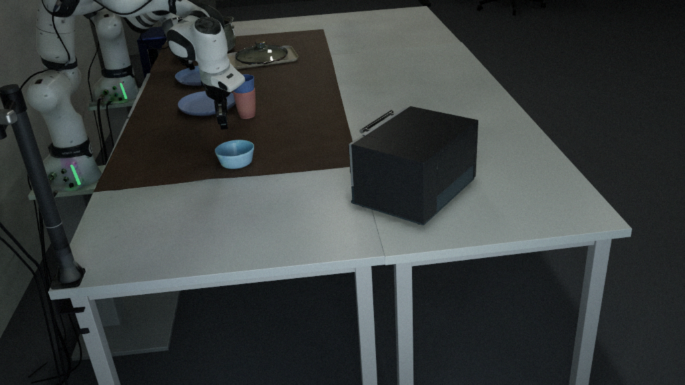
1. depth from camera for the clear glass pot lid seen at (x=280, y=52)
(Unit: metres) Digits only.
2.96
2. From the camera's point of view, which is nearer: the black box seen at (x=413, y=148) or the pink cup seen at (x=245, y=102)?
black box
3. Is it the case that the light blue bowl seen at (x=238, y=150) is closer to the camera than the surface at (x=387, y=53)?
yep
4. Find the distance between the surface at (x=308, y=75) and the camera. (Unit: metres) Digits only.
2.76
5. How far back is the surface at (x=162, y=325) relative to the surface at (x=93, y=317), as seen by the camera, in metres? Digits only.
0.92
